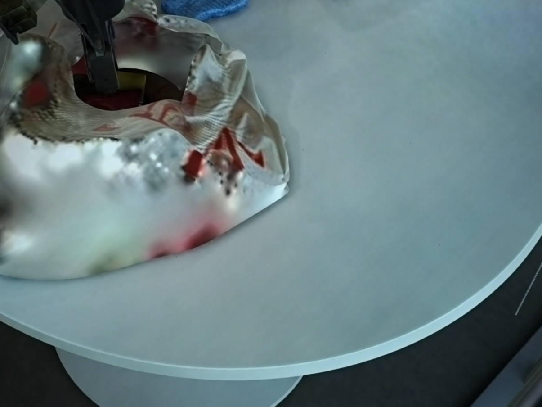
For this image, determine the depth of the surface at (166, 165).
a: 1.13 m b: 2.38 m c: 0.54 m d: 4.99 m
a

How much distance separates the camera from the surface at (78, 231)?
a: 1.11 m b: 2.11 m
a

The surface at (271, 383) and the surface at (278, 131): which of them is farther from the lens?
a: the surface at (271, 383) b: the surface at (278, 131)
a

What's the depth of the surface at (125, 106) in this frame?
a: 1.23 m b: 0.73 m c: 0.43 m
a

What depth would a depth sensor at the camera report for the surface at (491, 336)?
a: 2.06 m b: 1.14 m
a

Could you estimate how far the surface at (111, 164) is from the camera?
a: 2.06 m b: 7.04 m c: 3.81 m d: 1.11 m
d

Measure how far the surface at (125, 106) and the surface at (278, 131) are from each other.
a: 0.11 m b: 0.19 m
b

